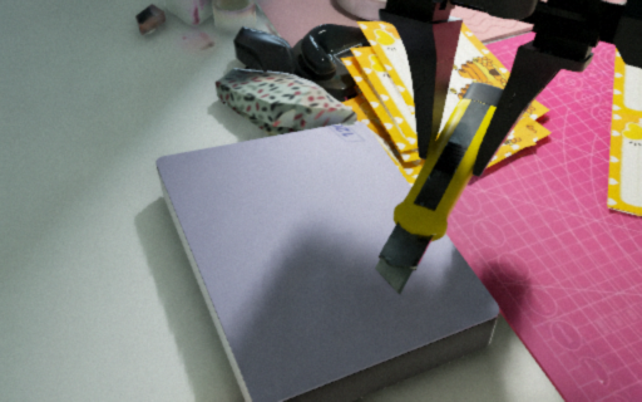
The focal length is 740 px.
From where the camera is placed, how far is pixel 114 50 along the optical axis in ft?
1.943

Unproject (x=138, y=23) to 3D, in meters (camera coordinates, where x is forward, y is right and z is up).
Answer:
(0.600, -0.147, 0.143)

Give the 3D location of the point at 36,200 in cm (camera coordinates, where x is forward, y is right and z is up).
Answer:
(48.0, -18.4, 0.0)

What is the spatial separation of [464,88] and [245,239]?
21.2 cm

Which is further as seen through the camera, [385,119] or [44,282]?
[385,119]

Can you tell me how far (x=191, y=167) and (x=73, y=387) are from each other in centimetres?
14.5

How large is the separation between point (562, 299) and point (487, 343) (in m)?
0.056

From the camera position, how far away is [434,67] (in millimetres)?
358

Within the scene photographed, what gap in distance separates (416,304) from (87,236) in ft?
0.688

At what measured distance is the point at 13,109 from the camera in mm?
543

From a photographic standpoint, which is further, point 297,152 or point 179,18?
point 179,18

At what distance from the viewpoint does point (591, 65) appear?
571 mm

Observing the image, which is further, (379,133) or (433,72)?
(379,133)

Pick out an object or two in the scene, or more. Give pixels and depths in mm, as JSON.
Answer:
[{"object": "patterned pouch", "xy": [300, 109], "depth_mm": 490}, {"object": "lavender box", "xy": [365, 377], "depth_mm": 368}, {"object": "small dark brown block", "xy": [144, 20], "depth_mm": 601}, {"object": "yellow craft knife", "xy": [447, 155], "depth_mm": 375}]

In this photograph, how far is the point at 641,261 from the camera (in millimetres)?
439

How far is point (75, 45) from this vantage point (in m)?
0.597

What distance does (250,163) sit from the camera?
0.458m

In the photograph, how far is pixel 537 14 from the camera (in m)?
0.343
